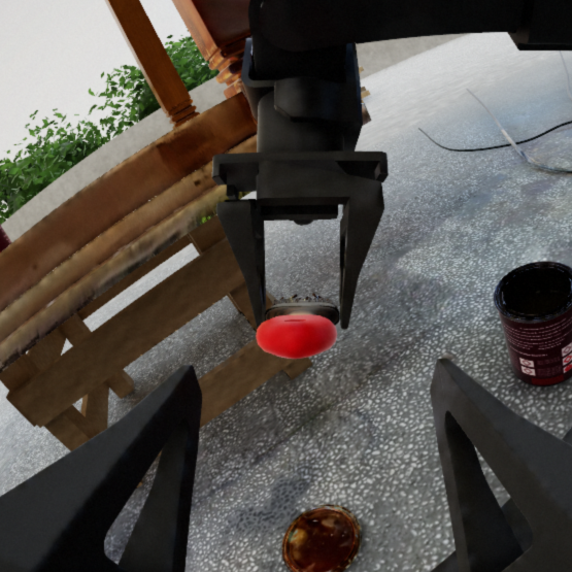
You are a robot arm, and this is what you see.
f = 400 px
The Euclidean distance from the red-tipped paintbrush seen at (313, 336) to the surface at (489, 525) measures 7.3 cm.
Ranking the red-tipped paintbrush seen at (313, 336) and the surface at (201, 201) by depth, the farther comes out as the surface at (201, 201).
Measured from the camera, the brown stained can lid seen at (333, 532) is 42.4 cm away.
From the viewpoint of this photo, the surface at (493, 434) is 6.7 cm away.
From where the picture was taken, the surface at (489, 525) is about 7.8 cm away.
